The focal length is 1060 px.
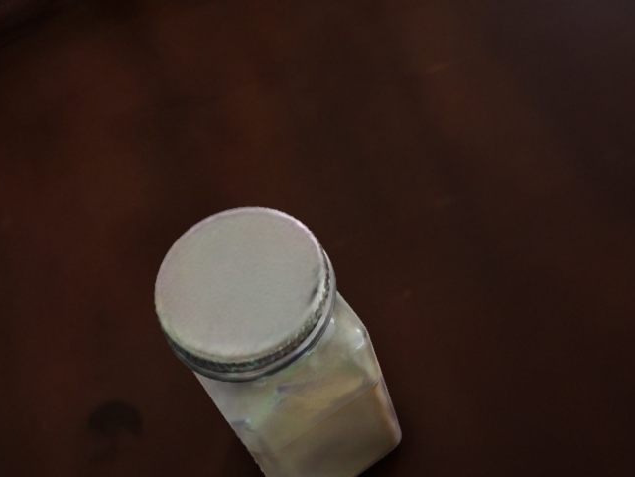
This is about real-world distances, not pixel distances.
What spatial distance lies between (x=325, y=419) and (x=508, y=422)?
0.075m

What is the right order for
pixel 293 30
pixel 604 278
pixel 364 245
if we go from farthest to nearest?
1. pixel 293 30
2. pixel 364 245
3. pixel 604 278

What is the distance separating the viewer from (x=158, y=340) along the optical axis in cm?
37.0

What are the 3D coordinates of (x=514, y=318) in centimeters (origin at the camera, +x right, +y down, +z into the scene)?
(6.5, 2.6, 34.8)

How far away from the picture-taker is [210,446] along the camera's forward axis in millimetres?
346

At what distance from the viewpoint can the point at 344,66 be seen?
417 millimetres

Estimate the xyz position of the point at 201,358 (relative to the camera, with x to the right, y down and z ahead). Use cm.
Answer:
(-2.7, 2.8, 24.5)

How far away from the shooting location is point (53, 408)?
36.4 cm

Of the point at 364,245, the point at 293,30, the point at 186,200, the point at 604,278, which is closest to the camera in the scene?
the point at 604,278

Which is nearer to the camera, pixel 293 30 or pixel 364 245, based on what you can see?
pixel 364 245

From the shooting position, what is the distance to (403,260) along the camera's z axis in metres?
0.367

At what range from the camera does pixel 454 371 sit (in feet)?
1.126

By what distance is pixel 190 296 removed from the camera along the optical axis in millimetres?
253

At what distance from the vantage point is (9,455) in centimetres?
35.8

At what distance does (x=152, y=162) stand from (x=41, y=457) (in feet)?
0.393

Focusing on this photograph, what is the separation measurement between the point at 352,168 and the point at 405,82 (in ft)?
0.140

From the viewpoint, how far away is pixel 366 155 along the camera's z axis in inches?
15.47

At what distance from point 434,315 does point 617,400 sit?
0.213 ft

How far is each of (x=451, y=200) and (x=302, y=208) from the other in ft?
0.178

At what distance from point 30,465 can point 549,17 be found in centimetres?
25.2

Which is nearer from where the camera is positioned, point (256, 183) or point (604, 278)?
point (604, 278)

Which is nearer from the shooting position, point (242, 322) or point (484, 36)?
point (242, 322)

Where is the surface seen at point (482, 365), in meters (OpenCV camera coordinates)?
(0.053, 0.041, 0.342)
